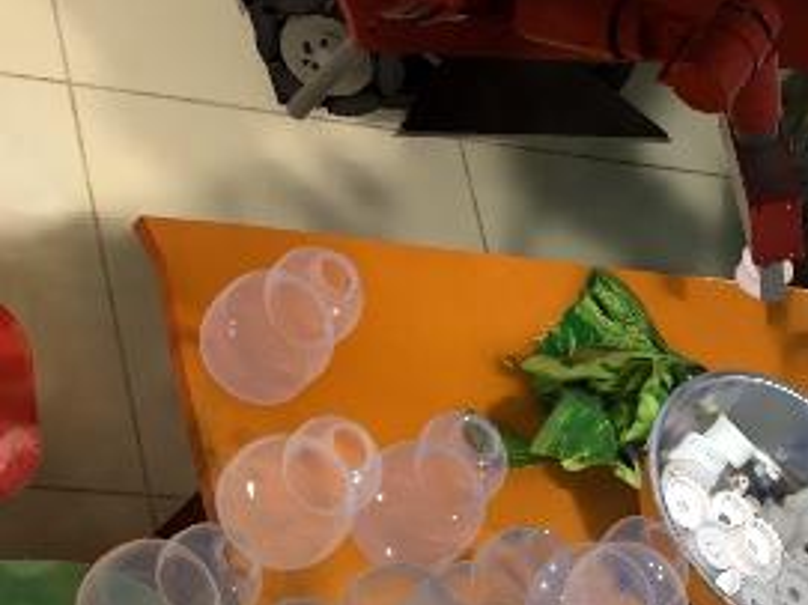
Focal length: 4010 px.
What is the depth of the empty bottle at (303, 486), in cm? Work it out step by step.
Actual size ≈ 9.8 cm
Edges: (256, 439), (348, 531)
Size in pixels = √((348 - 256)² + (531 - 439)²) = 130 px
Depth = focal length × actual size / size in pixels = 4010 × 9.8 / 130 = 302.3 cm
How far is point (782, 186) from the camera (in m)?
3.260
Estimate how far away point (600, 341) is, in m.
3.391
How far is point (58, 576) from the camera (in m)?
2.949
